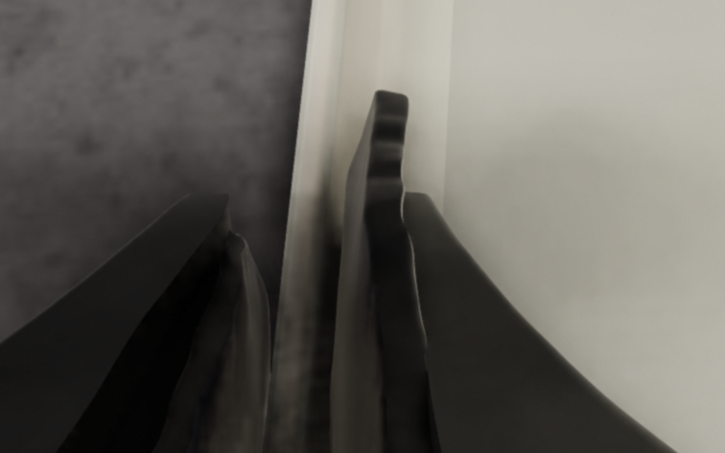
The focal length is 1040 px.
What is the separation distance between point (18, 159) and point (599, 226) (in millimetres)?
61

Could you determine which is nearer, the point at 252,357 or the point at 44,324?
the point at 44,324

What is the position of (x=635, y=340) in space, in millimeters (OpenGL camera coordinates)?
(27, -11, -102)

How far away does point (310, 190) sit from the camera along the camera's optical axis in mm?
92

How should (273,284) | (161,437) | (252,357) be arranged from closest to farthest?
(161,437) < (252,357) < (273,284)

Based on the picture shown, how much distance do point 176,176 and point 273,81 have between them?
0.050 ft

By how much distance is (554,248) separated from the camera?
10.5cm

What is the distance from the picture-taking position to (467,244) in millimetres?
105

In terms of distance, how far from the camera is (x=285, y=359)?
0.087 meters

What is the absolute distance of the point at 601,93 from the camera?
0.112 m

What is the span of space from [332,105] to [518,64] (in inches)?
1.05

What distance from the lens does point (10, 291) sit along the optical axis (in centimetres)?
10.5

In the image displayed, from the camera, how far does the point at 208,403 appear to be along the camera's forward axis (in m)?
0.061

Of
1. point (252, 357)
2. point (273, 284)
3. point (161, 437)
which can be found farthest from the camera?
point (273, 284)

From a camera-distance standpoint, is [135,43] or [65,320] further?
[135,43]

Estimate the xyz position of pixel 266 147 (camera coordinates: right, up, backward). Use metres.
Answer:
(-0.010, 0.008, -0.112)

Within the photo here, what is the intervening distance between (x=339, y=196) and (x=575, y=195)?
0.089 feet

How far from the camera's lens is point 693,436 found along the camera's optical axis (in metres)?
0.099

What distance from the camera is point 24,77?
0.374ft

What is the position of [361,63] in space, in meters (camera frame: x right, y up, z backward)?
(0.000, 0.016, -0.103)

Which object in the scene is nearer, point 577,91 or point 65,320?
point 65,320

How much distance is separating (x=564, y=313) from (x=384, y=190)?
0.129 ft
